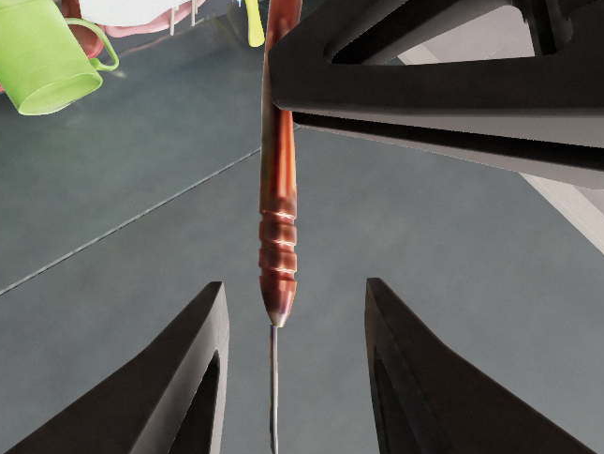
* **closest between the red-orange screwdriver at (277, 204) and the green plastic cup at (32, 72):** the red-orange screwdriver
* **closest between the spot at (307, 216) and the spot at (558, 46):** the spot at (558, 46)
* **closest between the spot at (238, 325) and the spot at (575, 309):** the spot at (238, 325)
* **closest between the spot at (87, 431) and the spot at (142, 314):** the spot at (87, 431)
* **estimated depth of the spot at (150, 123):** 599mm
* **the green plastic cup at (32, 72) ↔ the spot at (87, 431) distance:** 456mm
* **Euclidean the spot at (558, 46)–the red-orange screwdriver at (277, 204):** 64mm
